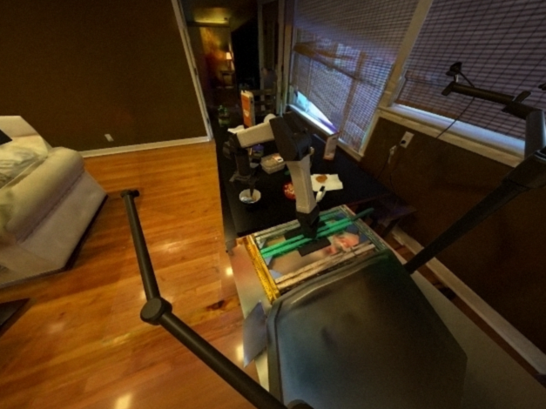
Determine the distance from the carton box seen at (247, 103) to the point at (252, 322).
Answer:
approximately 178.9 centimetres
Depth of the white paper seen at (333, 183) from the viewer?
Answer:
approximately 106.1 centimetres
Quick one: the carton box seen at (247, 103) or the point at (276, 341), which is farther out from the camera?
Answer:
the carton box seen at (247, 103)
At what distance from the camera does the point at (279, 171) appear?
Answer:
approximately 116.0 centimetres
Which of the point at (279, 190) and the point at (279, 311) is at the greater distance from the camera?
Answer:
the point at (279, 190)
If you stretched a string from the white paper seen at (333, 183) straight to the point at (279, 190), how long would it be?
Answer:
approximately 35.8 centimetres
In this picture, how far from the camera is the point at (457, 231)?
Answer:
approximately 44.2 centimetres
